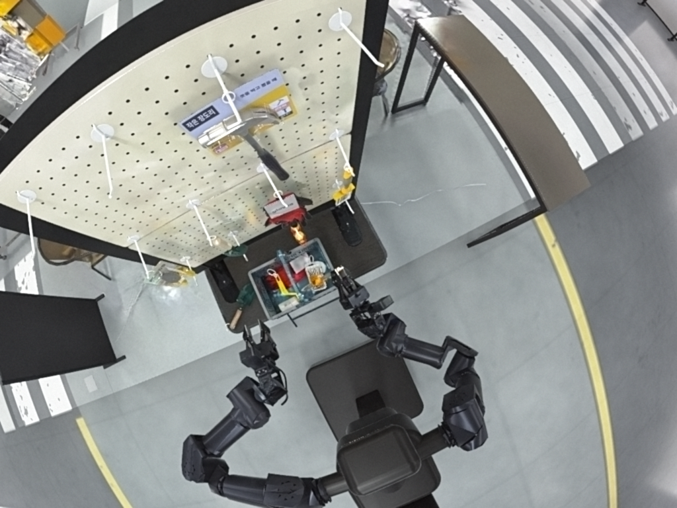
What's the camera depth reading for the green trowel near (246,294)? A rough figure will do. Don't use digits.
Answer: One hundred twenty-six centimetres.
Along the viewing direction, how far away is the point at (429,456)? A rough figure will do. Don't use digits.
Answer: Sixty-one centimetres.
Can you tell how far the point at (297,169) is from the camera? A rough figure will do. Don't use digits.
Answer: Seventy-two centimetres.
What's farther from the viewpoint: the point at (521,110) or the point at (501,231)?
Answer: The point at (501,231).
What's the z-distance of the point at (318,400) from the camera? A rough figure will do. Don't use digits.
Answer: One hundred sixty-seven centimetres.
